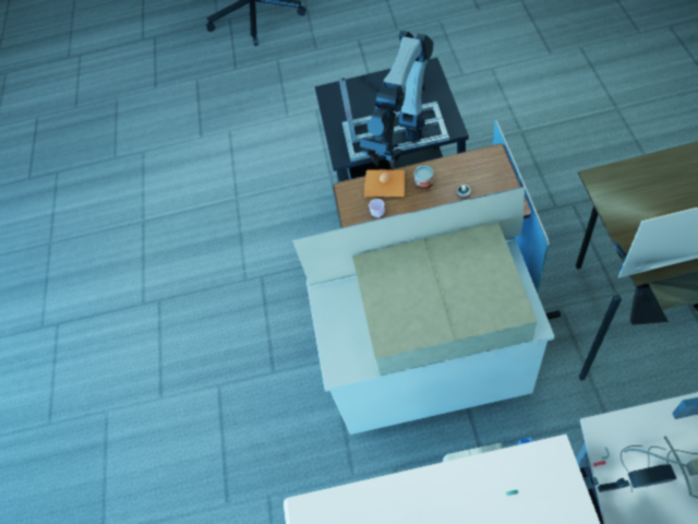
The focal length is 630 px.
Measured from the camera, the surface at (312, 120) is 3.49 meters away.
Measured from the camera, the orange cloth @ (372, 181) is 2.29 meters away.
Measured from the camera, the flattened carton @ (339, 245) is 2.06 meters away.
Measured from the camera, the surface at (283, 306) is 2.89 meters away.
